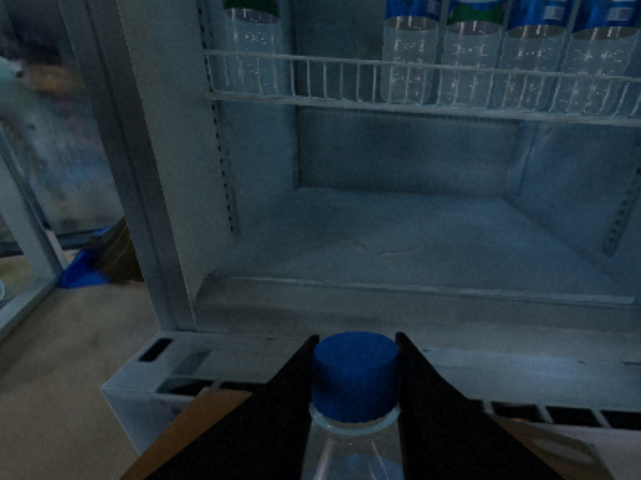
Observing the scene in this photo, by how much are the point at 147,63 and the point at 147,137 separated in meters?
0.06

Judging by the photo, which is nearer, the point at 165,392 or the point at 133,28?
the point at 133,28

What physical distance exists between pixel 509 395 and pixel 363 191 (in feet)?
1.77

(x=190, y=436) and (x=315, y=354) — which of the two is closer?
(x=315, y=354)

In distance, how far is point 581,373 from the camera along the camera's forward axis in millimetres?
258

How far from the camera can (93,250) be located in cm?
124.8

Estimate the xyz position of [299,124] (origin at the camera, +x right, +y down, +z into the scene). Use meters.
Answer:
(-0.032, -0.276, 0.684)

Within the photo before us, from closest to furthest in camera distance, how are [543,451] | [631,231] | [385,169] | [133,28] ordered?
[543,451]
[133,28]
[631,231]
[385,169]

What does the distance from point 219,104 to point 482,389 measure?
1.430ft

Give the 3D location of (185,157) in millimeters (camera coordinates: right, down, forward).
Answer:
(-128, -86, 325)

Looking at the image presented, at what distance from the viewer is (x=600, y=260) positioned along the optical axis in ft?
1.08

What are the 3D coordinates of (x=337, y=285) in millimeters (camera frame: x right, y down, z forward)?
(29, 53, 342)

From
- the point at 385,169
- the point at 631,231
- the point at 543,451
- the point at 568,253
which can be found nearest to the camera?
the point at 543,451

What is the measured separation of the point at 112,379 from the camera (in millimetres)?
315

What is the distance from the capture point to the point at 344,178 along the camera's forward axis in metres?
0.71

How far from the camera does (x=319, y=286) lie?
0.34 m

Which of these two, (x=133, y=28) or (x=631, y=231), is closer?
(x=133, y=28)

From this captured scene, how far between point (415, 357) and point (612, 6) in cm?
34.7

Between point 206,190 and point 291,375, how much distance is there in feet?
1.05

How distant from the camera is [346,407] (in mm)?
85

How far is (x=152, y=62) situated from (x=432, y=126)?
0.55 metres

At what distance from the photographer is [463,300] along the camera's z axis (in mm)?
307

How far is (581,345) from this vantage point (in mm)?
273
